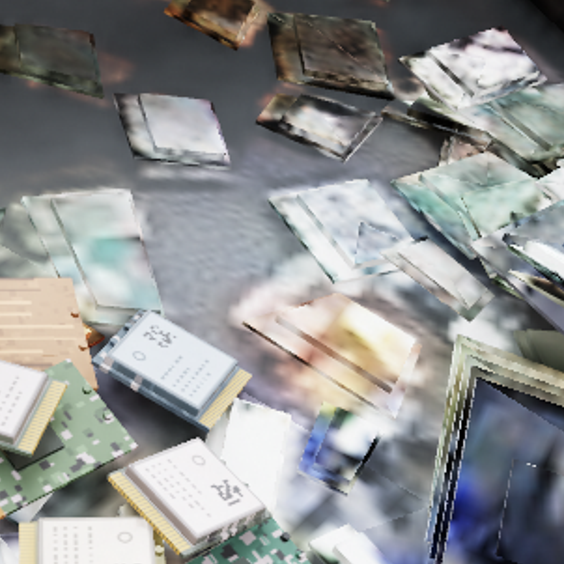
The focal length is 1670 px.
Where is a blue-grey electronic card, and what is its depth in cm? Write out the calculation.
Position in the image: (211, 376)
Endpoints: (116, 334), (231, 402)
Size in the image = √((231 - 116)² + (402 - 334)²) = 134 px
True size ≈ 2.4 cm
Distance from the camera = focal length × true size / size in the image = 1670 × 2.4 / 134 = 29.9 cm
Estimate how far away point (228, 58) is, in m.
0.371
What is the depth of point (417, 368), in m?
0.316
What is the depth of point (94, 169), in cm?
33.7
